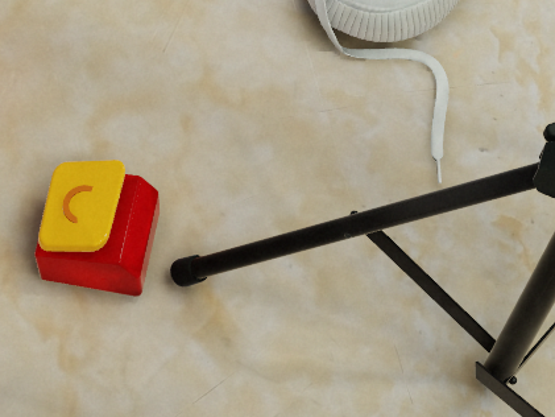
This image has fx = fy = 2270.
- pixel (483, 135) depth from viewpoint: 149 cm
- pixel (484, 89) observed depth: 151 cm
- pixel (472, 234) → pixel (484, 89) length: 11 cm
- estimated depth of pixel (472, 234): 146 cm
